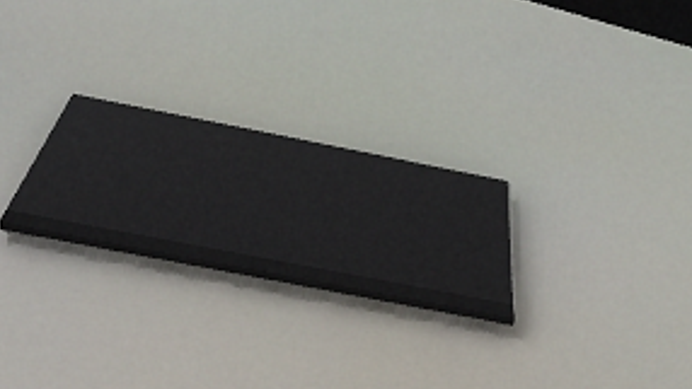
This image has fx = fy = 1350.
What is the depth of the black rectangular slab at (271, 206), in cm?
43.8
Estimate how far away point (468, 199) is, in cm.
45.8
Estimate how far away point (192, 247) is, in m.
0.42
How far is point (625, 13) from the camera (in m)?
1.08
